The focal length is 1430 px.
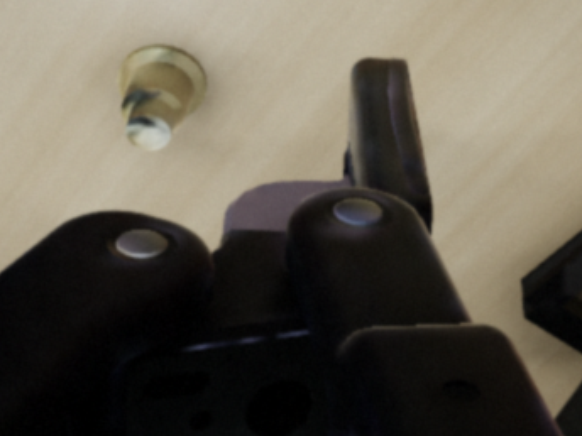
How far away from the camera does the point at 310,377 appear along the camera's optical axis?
0.394 feet

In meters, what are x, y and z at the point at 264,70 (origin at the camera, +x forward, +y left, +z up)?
(0.329, 0.006, 0.034)

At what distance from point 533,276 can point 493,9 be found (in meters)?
0.080

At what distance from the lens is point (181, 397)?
0.117 m

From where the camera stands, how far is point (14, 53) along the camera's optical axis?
12.98 inches

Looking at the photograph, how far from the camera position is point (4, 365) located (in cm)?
10.1

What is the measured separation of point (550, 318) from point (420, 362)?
0.907ft

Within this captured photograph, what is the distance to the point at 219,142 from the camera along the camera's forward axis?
0.344 meters

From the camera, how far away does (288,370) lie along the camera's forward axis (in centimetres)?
11.9

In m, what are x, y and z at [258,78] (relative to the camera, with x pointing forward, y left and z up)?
(0.331, 0.008, 0.033)

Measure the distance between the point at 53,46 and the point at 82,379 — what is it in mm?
233

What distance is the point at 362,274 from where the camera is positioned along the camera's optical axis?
0.113m

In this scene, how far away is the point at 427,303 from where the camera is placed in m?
0.110

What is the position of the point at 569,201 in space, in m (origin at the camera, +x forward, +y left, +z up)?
(0.351, -0.068, 0.004)

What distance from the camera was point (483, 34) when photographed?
32.0 cm
